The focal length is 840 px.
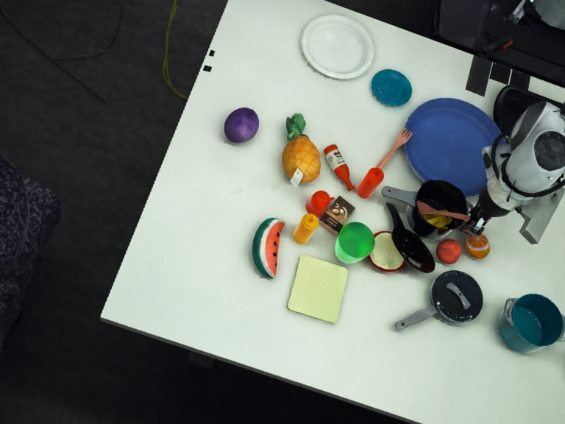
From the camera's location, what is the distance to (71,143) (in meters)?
2.587

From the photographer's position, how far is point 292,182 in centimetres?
174.0

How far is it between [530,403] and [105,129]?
153.1cm

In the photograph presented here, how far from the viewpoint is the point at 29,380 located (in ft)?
7.527

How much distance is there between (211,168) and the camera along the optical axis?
1.797 m

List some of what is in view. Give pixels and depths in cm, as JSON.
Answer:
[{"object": "small teal plate", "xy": [396, 82], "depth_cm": 197.8}, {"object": "toy watermelon slice", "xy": [266, 253], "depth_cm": 169.7}, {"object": "toy pineapple", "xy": [299, 154], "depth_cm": 176.4}, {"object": "white plate", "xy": [332, 50], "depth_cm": 197.6}, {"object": "black pan", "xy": [414, 255], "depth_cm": 177.7}]

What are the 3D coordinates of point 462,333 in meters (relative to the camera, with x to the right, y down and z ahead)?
(0.378, 0.256, 1.770)

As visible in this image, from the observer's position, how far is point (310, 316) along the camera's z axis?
5.600 ft

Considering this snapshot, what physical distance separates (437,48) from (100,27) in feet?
4.029

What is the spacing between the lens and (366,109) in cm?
193.6

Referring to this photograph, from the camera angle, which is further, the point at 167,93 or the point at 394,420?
the point at 167,93

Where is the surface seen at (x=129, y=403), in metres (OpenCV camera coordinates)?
(-0.422, 0.527, 2.327)

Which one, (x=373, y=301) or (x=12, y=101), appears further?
(x=12, y=101)

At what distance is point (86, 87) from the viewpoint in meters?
2.660

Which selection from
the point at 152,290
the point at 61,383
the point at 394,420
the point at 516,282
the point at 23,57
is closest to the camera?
the point at 152,290

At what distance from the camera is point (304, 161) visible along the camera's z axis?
1.765 m

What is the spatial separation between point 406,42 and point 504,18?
0.317 meters

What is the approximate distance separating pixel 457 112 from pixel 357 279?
0.493 metres
